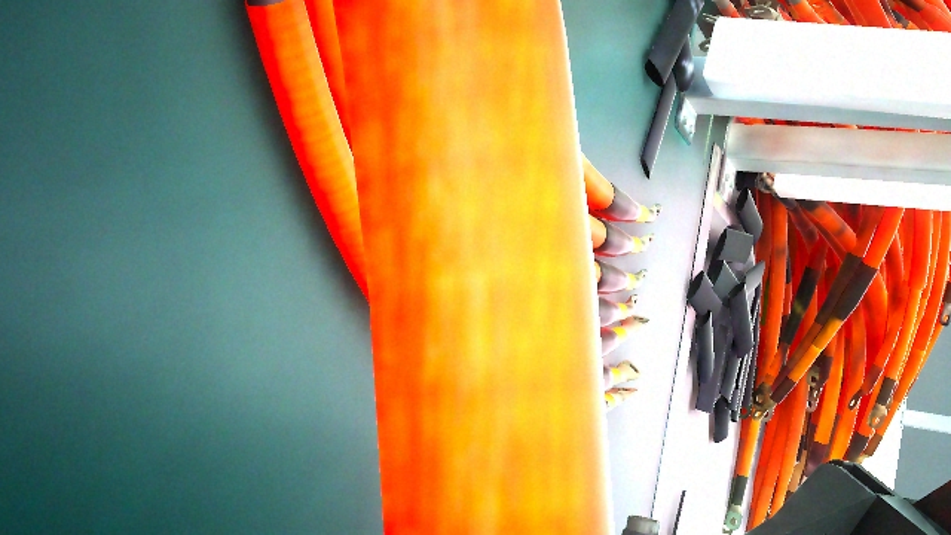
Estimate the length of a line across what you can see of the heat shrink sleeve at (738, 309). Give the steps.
Physical span ~ 6.4 cm
Endpoints: (735, 285), (745, 354)
Span in the image = sqrt((745 - 735)**2 + (354 - 285)**2) = 70 px
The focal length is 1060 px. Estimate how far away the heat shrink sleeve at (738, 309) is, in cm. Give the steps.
Distance = focal length * physical span / span in the image = 1060 * 6.4 / 70 = 96.9 cm
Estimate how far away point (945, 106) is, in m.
0.686
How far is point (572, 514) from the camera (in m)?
0.079
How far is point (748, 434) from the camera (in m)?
1.088
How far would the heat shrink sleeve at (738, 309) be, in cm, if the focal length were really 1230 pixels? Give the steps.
Distance = focal length * physical span / span in the image = 1230 * 6.4 / 70 = 112.5 cm
